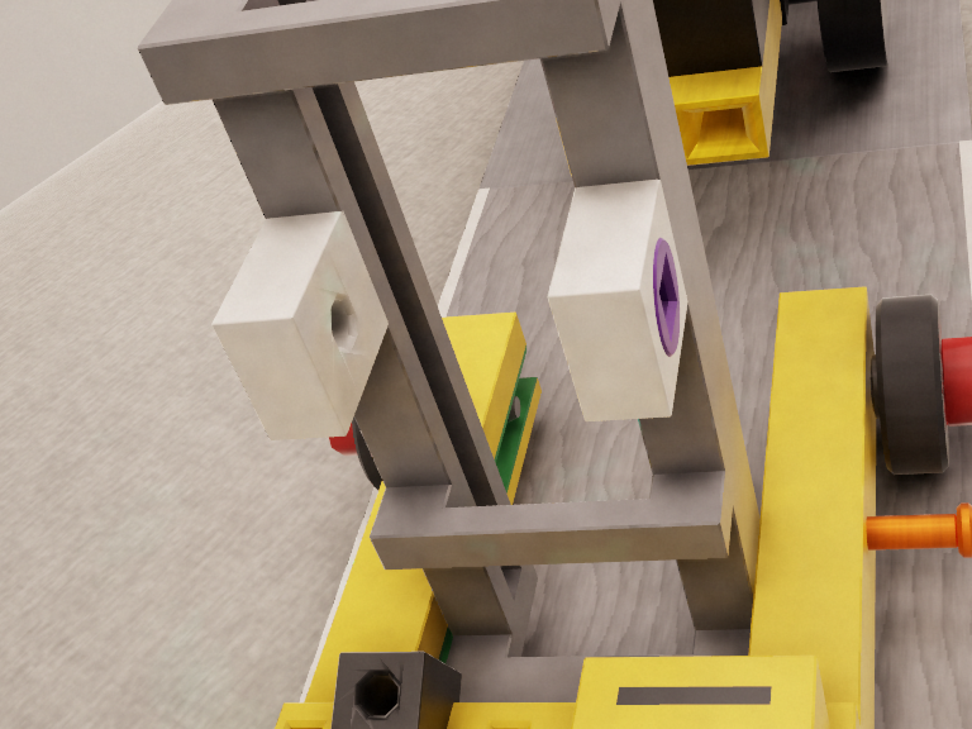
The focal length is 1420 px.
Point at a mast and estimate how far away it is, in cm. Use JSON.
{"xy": [347, 243], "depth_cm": 16.6}
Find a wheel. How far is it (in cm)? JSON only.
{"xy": [937, 382], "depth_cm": 22.5}
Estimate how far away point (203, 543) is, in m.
0.282
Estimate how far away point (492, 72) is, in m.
0.410
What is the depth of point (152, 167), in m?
0.432
